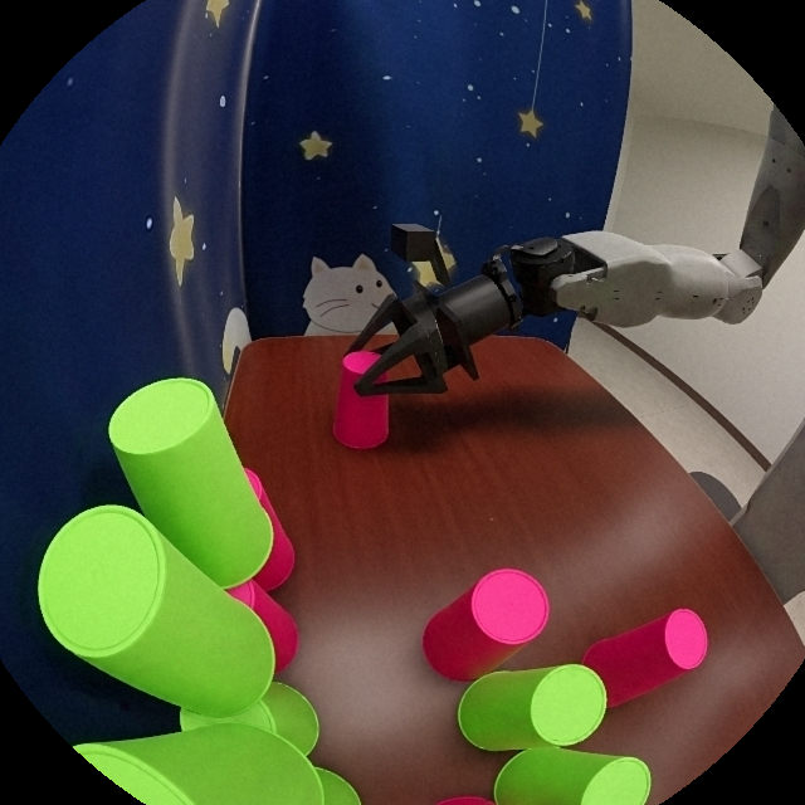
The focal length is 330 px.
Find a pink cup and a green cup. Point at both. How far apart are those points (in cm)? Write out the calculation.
Pink cup: pixel (352, 418), depth: about 30.9 cm
Green cup: pixel (569, 717), depth: about 8.3 cm
Offset in the image plane: about 17.3 cm
Depth offset = 30.9 - 8.3 = 22.6 cm
Straight-line distance = sqrt(offset in the image plane^2 + depth offset^2) = sqrt(17.3^2 + 22.6^2) = 28.5 cm
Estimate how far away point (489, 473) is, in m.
0.32
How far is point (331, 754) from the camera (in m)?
0.11
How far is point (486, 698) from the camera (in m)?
0.12
